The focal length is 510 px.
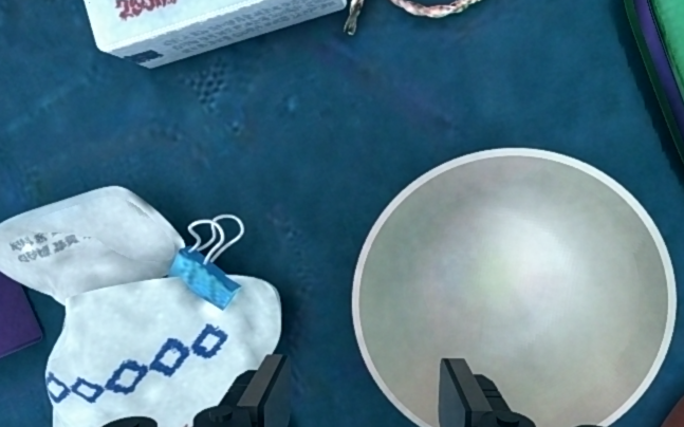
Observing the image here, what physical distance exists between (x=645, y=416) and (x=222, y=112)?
260 mm

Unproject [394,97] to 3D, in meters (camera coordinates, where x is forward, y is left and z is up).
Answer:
(0.247, -0.026, 0.055)

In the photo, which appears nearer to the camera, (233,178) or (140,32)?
(140,32)

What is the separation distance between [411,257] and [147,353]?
0.416ft

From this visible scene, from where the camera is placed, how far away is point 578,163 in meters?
0.176

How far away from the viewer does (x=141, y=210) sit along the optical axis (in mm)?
233

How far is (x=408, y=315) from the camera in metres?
0.232

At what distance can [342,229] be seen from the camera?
0.257 metres

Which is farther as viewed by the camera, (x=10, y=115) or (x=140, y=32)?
(x=10, y=115)

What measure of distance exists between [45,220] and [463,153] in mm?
195

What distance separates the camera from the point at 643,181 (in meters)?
0.229

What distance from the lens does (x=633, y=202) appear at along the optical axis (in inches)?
6.83

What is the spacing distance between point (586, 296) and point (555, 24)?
0.124 metres

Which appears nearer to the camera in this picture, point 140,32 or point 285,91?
point 140,32

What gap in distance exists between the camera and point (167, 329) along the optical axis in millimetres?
232

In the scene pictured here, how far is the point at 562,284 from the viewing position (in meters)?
0.226

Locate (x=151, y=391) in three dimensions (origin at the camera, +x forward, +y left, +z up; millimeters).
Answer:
(229, 86, -81)
